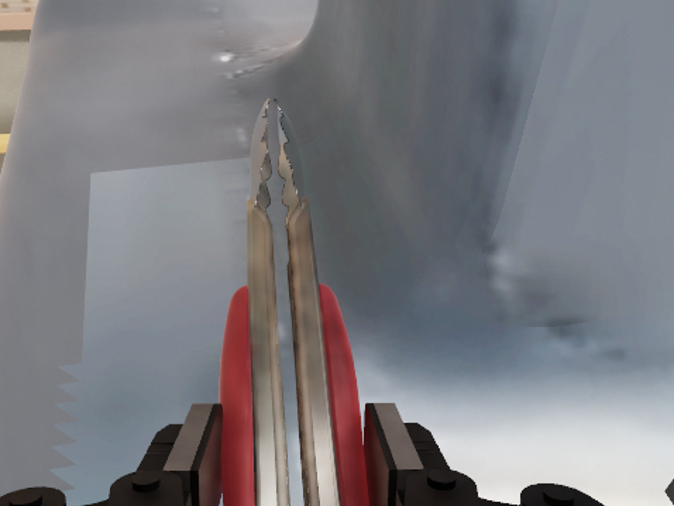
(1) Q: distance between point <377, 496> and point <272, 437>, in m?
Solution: 0.028m.
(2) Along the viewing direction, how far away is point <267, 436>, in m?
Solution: 0.145m.
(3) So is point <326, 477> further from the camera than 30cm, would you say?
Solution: No.
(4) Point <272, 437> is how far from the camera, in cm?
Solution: 14.5cm.
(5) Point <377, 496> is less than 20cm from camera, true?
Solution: Yes.
